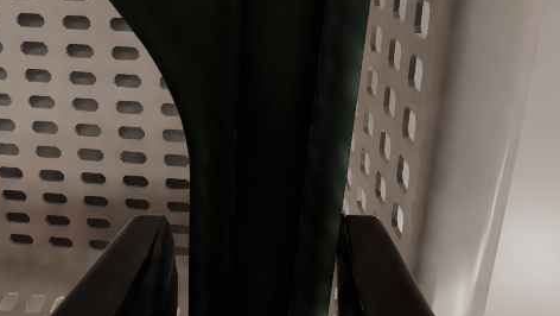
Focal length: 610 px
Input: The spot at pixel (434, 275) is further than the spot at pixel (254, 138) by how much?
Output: 2.6 centimeters
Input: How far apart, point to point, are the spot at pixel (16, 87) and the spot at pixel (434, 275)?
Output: 16.4 centimeters
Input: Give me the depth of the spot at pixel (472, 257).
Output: 10.8 centimeters
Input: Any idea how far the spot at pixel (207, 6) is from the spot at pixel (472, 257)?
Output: 6.5 centimeters
